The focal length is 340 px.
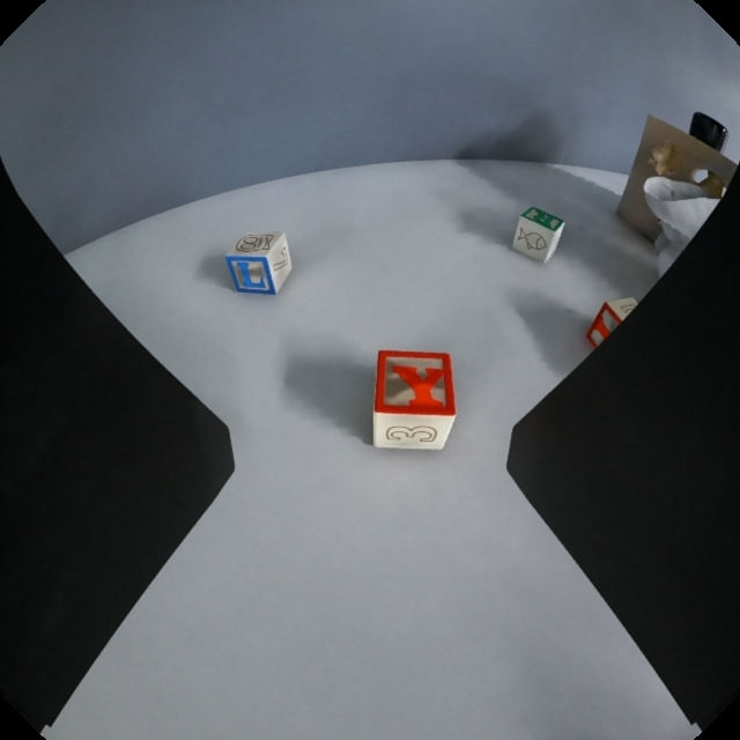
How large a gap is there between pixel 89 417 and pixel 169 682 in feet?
0.441

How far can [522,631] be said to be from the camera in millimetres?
93

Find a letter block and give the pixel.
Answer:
(537, 226)

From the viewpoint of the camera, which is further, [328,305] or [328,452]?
[328,305]

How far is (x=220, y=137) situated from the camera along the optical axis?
27.7 centimetres

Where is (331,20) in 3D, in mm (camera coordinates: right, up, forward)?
(-39, 353, 209)

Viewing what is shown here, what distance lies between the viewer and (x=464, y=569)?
111mm

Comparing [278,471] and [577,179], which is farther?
[577,179]

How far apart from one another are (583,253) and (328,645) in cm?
32.5

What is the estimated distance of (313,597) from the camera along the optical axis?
0.105 metres

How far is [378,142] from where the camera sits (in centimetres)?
34.2

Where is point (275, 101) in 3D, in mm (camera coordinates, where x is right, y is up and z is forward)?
(-99, 282, 268)

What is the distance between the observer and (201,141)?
273 mm

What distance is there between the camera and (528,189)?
1.090ft

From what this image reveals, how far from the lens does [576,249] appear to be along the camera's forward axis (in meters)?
0.250

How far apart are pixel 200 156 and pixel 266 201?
0.103 m

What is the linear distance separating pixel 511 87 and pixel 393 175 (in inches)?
8.81

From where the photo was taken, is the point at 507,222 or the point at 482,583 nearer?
the point at 482,583
